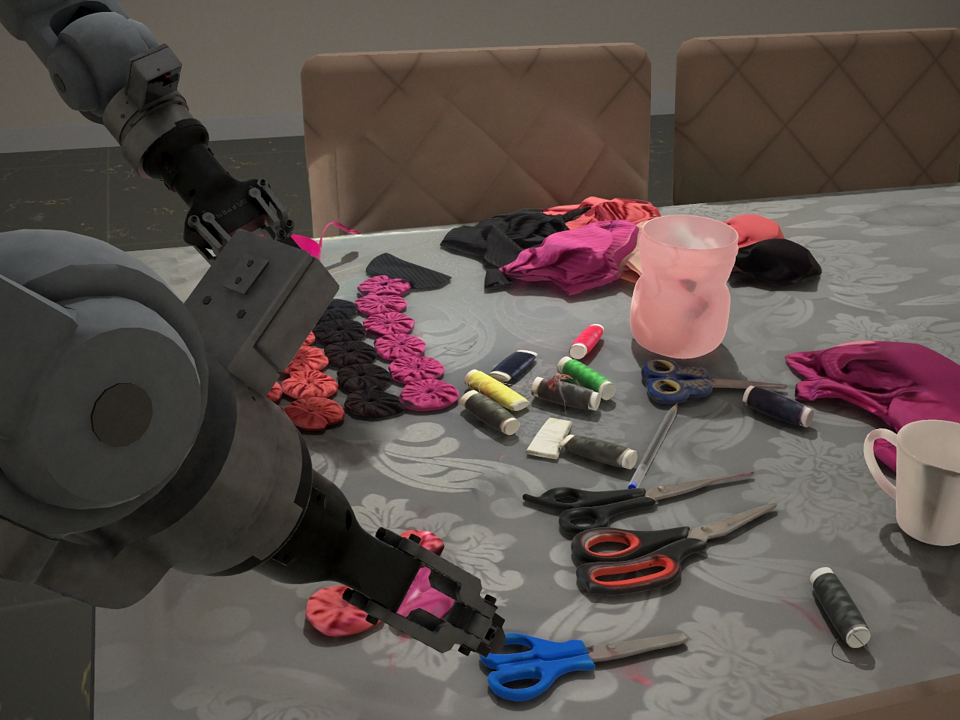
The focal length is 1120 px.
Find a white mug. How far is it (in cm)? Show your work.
Location: (937, 523)
Endpoints: (912, 422), (912, 536)
Span in pixels = 536 - 422 = 114 px
Physical span ≈ 8.2 cm
Distance = focal length * physical span / span in pixels = 1120 * 8.2 / 114 = 80.6 cm
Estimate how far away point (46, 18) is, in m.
1.047
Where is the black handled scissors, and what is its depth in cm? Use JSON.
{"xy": [595, 502], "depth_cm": 82.5}
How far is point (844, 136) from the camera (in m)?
1.526
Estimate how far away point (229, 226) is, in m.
1.024
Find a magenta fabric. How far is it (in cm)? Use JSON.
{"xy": [579, 269], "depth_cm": 118.4}
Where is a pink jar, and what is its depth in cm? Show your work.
Location: (679, 288)
Endpoints: (672, 357), (692, 215)
Span in pixels = sqrt((692 - 672)^2 + (357 - 215)^2) = 143 px
Physical span ≈ 14.0 cm
Distance = focal length * physical span / span in pixels = 1120 * 14.0 / 143 = 109.7 cm
